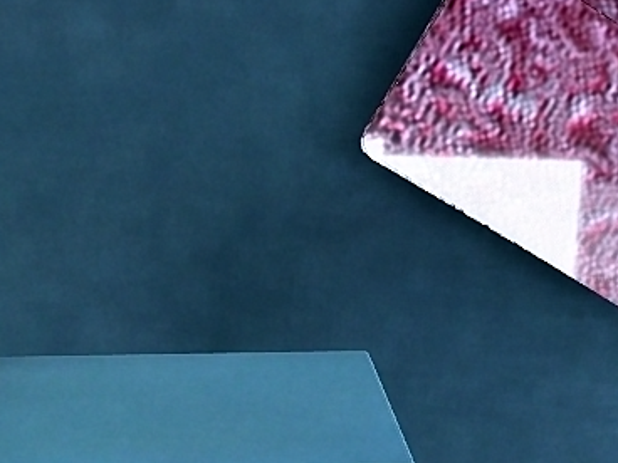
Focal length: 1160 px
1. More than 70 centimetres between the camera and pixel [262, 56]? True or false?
false
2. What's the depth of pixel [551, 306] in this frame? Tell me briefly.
About 31.5 centimetres from the camera.
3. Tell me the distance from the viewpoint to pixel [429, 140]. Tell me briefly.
That's 28.8 centimetres.
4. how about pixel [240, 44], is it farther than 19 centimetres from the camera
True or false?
true
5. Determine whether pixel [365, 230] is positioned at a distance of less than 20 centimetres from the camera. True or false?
false
